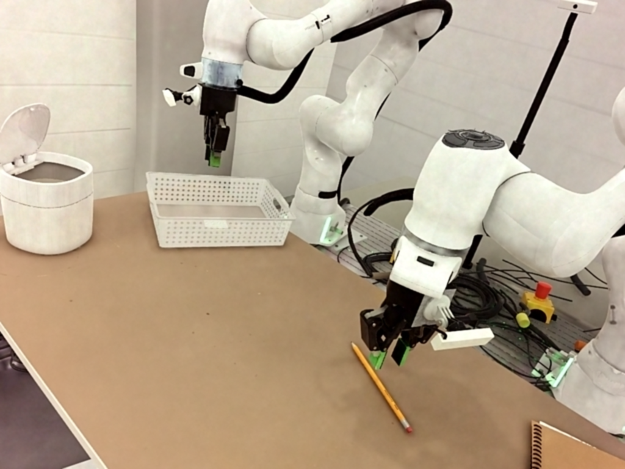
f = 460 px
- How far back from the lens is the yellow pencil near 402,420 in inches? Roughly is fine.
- In this image, the depth of the yellow pencil near 402,420 is roughly 26 inches.
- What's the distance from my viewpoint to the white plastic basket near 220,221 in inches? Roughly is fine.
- The distance from the camera to the white plastic basket near 220,221 is 36 inches.
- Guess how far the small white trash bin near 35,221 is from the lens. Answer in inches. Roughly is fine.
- The small white trash bin near 35,221 sits 31 inches from the camera.
